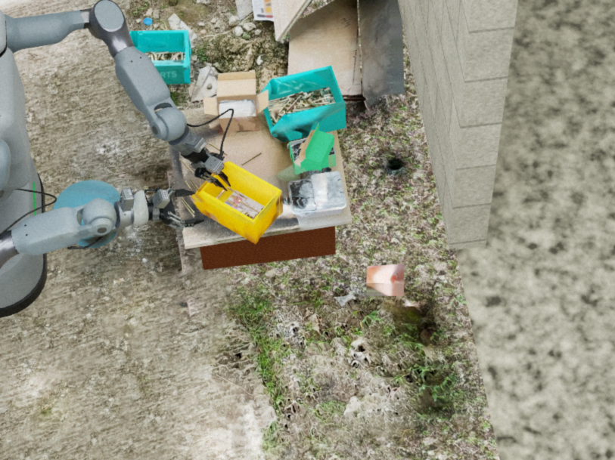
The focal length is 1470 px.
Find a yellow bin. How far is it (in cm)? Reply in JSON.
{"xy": [252, 188], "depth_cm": 445.2}
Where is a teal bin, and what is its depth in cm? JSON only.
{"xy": [321, 75], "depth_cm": 463.2}
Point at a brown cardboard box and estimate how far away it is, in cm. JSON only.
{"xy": [225, 91], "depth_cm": 462.5}
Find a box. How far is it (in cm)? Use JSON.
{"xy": [312, 157], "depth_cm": 445.5}
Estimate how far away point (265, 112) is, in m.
4.605
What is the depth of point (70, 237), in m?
4.124
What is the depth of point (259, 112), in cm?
456.9
